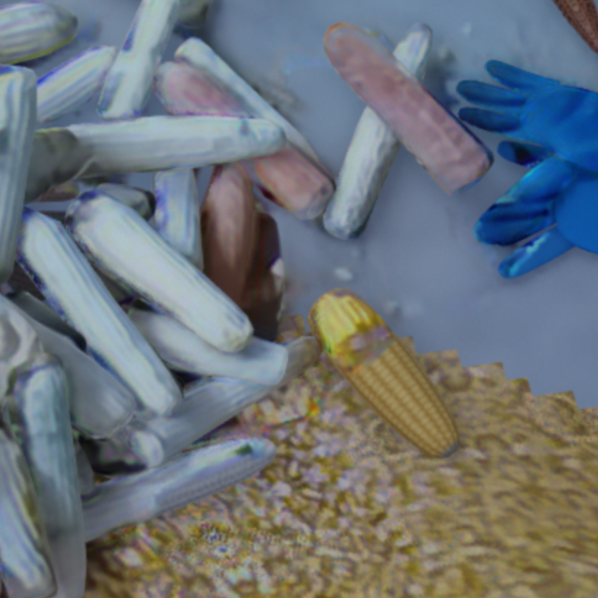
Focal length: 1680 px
[INFO] point (18, 370) distance from lens: 1.10 metres
[INFO] Euclidean distance the loose pink cob at (461, 173) to point (568, 570): 0.33 metres
[INFO] dist point (163, 148) to point (69, 31): 0.16 metres
[INFO] farther from lens, point (568, 570) or point (69, 31): point (69, 31)
